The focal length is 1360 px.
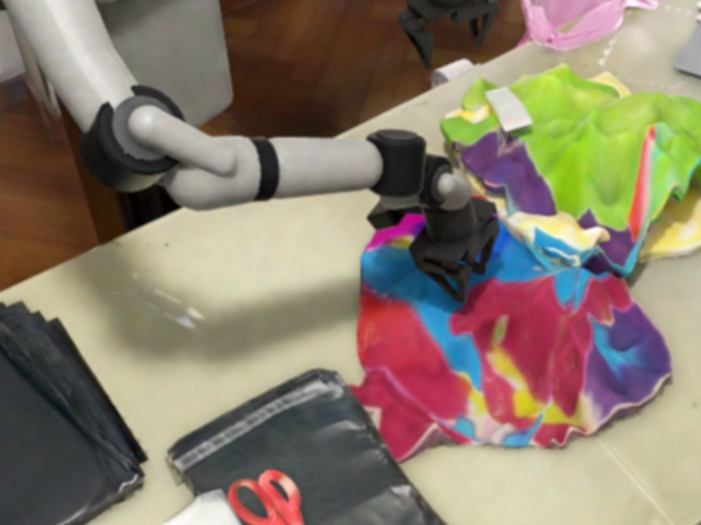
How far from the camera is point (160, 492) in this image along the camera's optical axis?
1.533 meters

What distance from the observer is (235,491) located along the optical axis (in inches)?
59.40

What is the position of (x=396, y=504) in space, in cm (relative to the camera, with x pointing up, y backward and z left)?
(-26.8, -149.9, -5.1)

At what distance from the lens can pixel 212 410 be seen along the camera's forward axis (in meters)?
1.601

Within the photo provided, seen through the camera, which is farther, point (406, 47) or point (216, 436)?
point (406, 47)

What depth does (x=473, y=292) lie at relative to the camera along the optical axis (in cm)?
165.5

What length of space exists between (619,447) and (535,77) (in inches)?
22.39

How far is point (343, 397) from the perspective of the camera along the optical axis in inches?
62.53

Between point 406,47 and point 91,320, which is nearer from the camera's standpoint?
point 91,320

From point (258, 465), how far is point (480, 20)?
176.1cm

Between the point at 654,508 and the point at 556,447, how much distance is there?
13.0cm

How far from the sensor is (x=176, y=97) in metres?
1.663

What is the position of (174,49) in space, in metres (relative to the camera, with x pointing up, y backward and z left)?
(0.250, -1.612, 0.205)

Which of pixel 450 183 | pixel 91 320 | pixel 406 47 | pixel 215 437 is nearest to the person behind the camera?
pixel 450 183

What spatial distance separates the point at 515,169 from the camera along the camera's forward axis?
1.721 m

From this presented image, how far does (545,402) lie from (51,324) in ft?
1.995

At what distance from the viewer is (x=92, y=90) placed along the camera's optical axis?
1265mm
